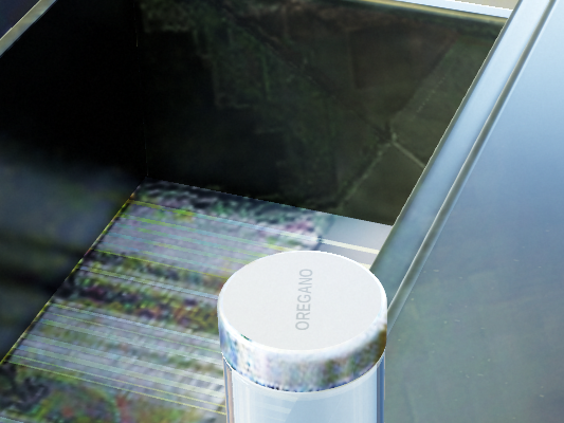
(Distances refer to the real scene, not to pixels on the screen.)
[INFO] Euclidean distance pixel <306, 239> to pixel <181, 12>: 0.144 m
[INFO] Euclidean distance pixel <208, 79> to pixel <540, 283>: 0.390 m
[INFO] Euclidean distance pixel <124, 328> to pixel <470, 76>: 0.224 m
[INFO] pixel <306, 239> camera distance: 0.951 m
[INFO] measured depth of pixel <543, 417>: 0.539 m
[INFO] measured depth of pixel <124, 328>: 0.890 m
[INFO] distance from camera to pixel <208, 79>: 0.948 m
